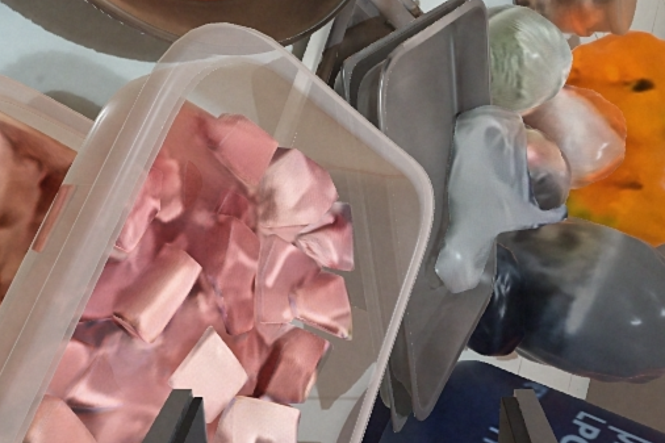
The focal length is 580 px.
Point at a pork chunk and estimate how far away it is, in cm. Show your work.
Position in the image: (229, 143)
Edges: (215, 126), (267, 166)
Size in the image = √((267 − 215)² + (166 − 126)²) = 66 px
Actual size ≈ 4.4 cm
Depth = focal length × actual size / size in the image = 580 × 4.4 / 66 = 38.7 cm
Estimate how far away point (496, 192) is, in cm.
66.2
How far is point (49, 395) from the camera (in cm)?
27.5
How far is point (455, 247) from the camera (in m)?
0.674
